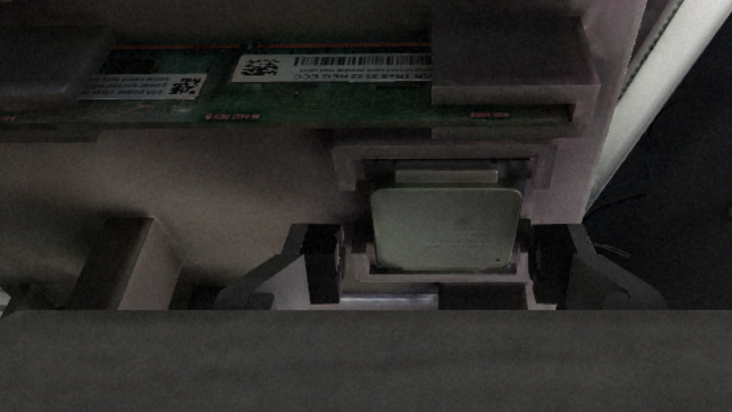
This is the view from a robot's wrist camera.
Q1. Distance of point (115,211) from the gripper fingertips? Round it.
A1. roughly 11 cm

Q2. Can you tell me how I should move the hand, sideways, vertically and forward or back, to get to point (691,61)? Round it.
A2. 7 cm right, then 5 cm up, then 1 cm forward

Q3. Does the hand's line of travel pass point (127,158) at a distance of 4 cm or less?
A3. nope

